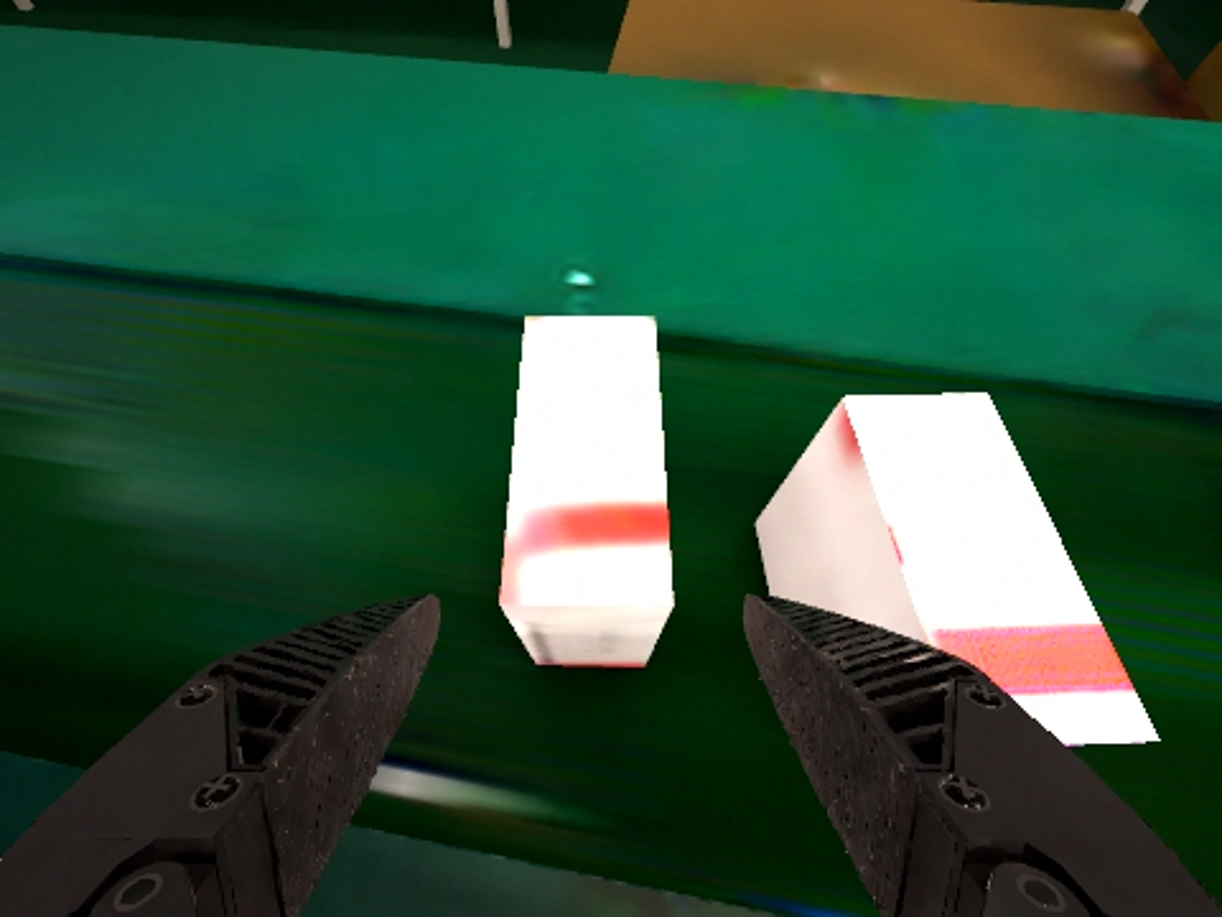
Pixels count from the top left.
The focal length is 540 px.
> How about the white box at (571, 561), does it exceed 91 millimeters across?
No.
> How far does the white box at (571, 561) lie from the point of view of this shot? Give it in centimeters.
19.5 centimeters.
